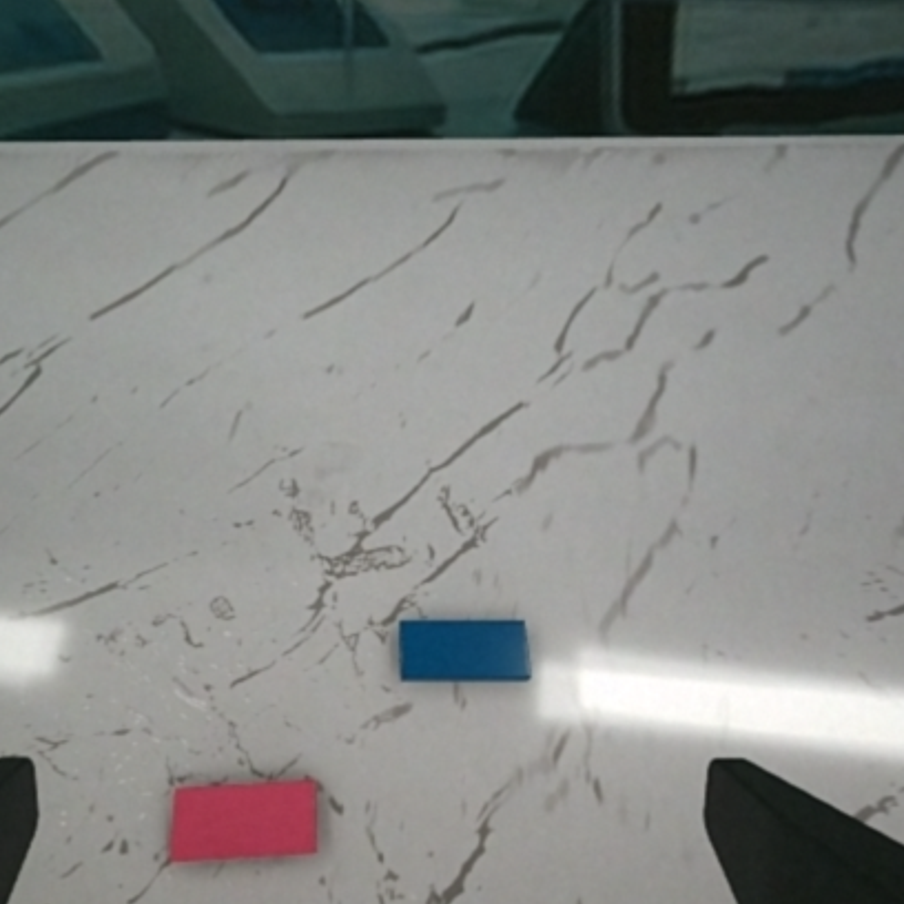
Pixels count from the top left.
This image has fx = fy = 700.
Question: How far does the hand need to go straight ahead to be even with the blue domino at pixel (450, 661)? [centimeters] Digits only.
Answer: 14

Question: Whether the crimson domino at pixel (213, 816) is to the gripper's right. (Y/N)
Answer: N.

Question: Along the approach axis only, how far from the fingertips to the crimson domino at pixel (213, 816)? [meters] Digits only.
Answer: 0.11

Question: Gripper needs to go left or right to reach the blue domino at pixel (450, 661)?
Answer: right

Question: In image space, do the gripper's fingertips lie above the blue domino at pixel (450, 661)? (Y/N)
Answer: N.

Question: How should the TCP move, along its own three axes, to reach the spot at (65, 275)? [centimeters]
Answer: left 14; up 8; forward 26

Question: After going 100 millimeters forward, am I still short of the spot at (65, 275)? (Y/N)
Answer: Y.

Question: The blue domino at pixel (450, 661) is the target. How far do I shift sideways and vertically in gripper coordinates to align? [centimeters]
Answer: right 3; down 6

